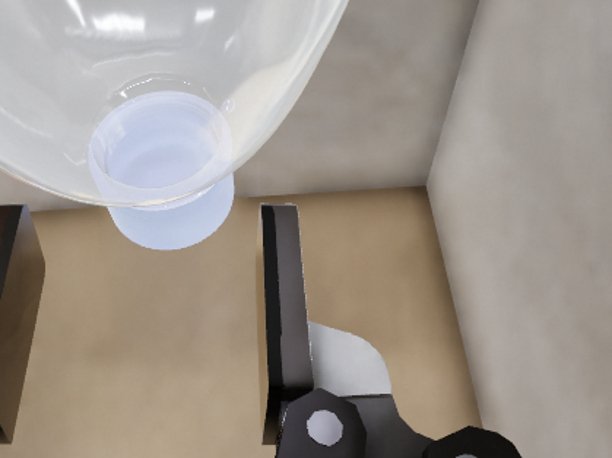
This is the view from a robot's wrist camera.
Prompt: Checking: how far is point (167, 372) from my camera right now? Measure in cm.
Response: about 20.2 cm

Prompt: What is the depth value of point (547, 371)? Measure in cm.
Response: about 14.9 cm

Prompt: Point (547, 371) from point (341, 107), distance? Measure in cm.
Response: about 8.7 cm

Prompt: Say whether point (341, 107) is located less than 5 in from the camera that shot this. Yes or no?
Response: no

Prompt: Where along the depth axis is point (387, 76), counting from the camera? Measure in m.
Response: about 0.186 m

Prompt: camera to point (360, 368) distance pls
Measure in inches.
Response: about 4.3 in

